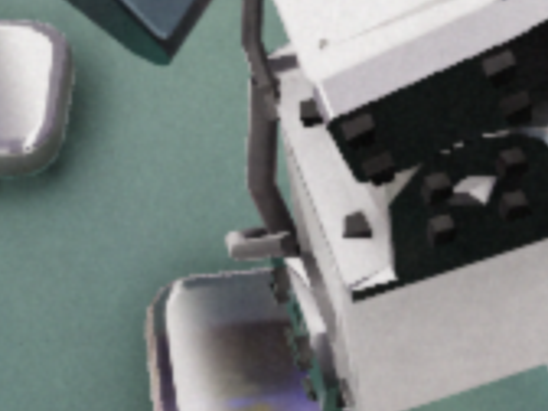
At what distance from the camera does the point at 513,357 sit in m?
0.340

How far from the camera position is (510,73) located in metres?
0.267

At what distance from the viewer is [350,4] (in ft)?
0.895

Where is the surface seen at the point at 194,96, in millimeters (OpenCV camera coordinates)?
(-17, -24, 544)

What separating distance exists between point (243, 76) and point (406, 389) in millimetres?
217

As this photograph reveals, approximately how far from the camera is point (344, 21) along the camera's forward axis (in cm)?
27.2

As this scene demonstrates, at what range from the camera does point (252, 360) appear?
489 millimetres

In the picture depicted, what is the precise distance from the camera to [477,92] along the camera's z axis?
27.2cm

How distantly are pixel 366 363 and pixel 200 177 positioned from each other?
20.5cm

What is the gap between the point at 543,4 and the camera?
26.6 cm

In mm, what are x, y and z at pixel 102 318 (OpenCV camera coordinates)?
(-35, 23, 507)

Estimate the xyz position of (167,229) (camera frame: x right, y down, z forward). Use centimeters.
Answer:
(-2.2, 0.5, 52.1)

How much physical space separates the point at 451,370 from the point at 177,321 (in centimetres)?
16.3

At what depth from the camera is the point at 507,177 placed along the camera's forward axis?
0.936ft

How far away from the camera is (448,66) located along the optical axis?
266 mm
